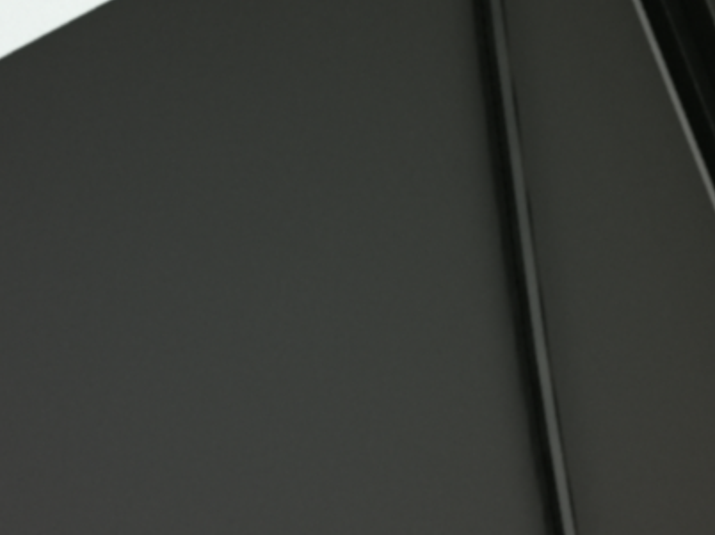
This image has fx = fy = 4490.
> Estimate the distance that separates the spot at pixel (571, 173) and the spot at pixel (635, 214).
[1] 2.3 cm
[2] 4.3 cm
1
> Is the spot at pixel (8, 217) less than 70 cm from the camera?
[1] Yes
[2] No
2
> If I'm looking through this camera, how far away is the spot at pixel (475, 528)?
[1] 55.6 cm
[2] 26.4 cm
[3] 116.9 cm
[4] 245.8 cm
3
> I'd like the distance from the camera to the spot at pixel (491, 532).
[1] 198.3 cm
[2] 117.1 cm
2
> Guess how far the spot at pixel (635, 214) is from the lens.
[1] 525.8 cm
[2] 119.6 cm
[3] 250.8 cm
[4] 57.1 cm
2
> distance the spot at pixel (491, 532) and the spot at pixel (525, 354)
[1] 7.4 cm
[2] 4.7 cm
2
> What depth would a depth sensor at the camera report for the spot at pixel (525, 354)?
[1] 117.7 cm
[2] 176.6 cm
1
